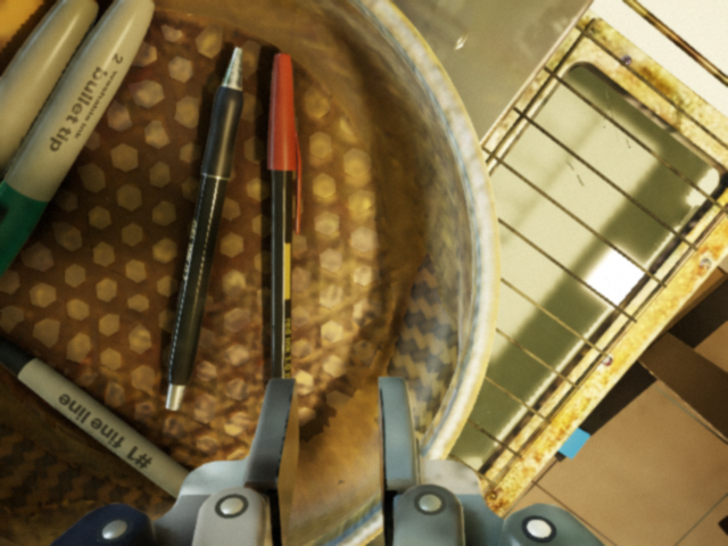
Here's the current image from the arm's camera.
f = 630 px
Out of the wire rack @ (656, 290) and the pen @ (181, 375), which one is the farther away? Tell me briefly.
The wire rack is the more distant one.

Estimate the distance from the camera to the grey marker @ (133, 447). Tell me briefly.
25.7 cm from the camera.

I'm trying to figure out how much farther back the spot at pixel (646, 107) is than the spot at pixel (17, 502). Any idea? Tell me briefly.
Depth difference is 15.5 cm.

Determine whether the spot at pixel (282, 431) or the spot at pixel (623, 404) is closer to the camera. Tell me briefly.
It's the spot at pixel (282, 431).

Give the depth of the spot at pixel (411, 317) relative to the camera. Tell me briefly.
It's roughly 25.3 cm from the lens.

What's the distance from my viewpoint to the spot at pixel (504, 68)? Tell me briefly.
24.2 cm.

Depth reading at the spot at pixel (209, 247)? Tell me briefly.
That's 24.5 cm.

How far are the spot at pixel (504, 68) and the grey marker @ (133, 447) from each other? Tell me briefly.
About 20.9 cm apart.

